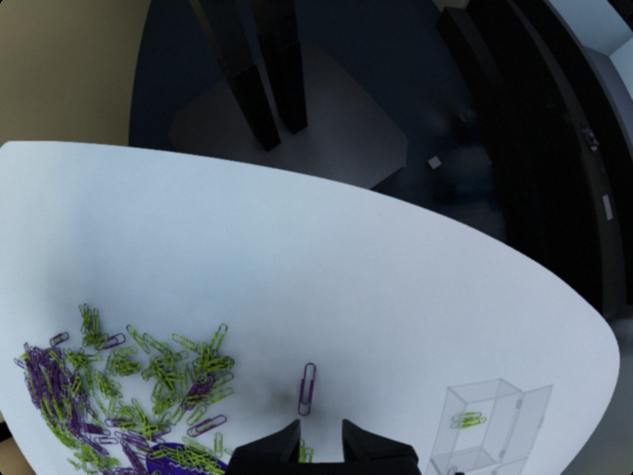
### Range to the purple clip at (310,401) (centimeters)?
About 18.5 centimeters.

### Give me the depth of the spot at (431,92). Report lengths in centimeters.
About 101.9 centimeters.

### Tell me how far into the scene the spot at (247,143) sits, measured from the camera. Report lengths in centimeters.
About 75.4 centimeters.

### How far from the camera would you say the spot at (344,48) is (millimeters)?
About 1046 millimeters.

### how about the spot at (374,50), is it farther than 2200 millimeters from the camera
No.

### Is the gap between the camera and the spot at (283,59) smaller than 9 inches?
No.

